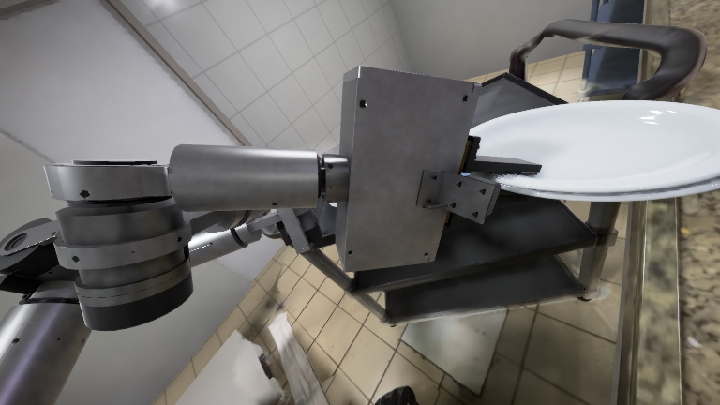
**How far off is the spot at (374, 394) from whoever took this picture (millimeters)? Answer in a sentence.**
The image puts the spot at (374, 394) at a depth of 1080 millimeters.

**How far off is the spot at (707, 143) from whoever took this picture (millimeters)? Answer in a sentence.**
The image puts the spot at (707, 143) at a depth of 161 millimeters.

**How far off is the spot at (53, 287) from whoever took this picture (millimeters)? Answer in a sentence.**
The image puts the spot at (53, 287) at a depth of 293 millimeters.

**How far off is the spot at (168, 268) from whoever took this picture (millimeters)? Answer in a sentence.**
The image puts the spot at (168, 268) at a depth of 136 millimeters.

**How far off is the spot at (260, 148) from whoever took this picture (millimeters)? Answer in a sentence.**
The image puts the spot at (260, 148) at a depth of 140 millimeters.

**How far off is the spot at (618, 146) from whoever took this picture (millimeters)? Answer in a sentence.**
The image puts the spot at (618, 146) at a depth of 202 millimeters.

